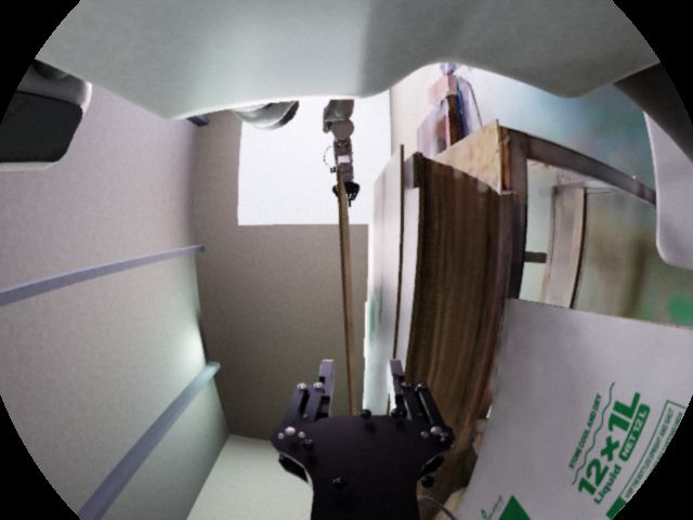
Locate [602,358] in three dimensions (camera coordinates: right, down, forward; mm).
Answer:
(252, 96, 148)

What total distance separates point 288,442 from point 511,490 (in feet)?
1.311

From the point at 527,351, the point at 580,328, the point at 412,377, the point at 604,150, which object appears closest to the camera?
the point at 580,328

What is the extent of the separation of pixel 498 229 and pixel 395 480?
37.3cm

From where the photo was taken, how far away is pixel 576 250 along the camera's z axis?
0.717m

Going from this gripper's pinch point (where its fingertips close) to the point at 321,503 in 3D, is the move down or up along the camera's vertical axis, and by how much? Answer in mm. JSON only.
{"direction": "down", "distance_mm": 19}

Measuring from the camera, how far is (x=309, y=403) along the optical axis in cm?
12.9

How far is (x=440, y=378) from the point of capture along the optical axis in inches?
15.21

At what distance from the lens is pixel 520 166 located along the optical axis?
0.401 metres

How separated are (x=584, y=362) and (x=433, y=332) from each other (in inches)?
9.02

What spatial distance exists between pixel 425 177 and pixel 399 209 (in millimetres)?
69

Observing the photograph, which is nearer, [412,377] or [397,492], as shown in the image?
[397,492]

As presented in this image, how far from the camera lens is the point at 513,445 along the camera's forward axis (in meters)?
0.254

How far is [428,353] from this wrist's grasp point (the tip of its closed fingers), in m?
0.246

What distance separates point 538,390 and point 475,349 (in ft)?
0.526

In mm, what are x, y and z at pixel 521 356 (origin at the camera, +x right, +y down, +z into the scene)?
(252, 139, 291)

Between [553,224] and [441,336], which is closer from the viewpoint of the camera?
[441,336]

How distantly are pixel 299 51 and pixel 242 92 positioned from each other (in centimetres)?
5.8

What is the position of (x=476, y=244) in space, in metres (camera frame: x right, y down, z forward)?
(0.205, -0.025, 0.367)

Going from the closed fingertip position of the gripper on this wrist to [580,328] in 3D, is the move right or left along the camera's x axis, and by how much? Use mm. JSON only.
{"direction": "right", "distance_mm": 242}

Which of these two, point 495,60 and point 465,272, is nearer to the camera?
point 495,60

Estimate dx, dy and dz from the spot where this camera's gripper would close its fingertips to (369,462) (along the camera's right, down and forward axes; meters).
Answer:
(0.000, 0.012, -0.082)

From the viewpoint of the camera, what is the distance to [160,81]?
9.7cm

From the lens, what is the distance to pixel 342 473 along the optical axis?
0.272 ft

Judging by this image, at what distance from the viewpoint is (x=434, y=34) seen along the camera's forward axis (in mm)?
90

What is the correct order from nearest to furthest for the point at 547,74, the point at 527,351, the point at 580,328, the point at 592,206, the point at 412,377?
the point at 547,74
the point at 580,328
the point at 527,351
the point at 412,377
the point at 592,206

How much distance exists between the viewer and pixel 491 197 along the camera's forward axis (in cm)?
35.7
